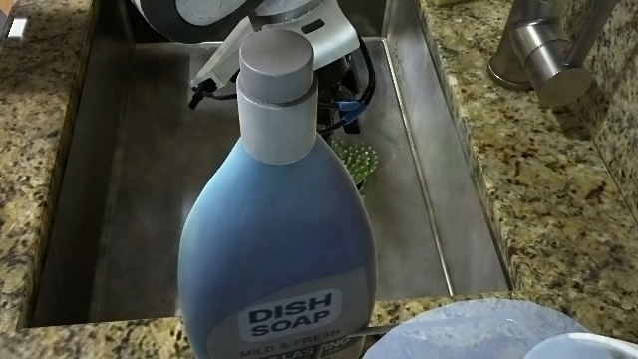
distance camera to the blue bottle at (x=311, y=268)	28.4 cm
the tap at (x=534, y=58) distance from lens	55.0 cm
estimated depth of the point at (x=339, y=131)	80.1 cm
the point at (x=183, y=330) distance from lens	44.4 cm
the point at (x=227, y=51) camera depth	61.4 cm
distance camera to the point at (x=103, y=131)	70.1 cm
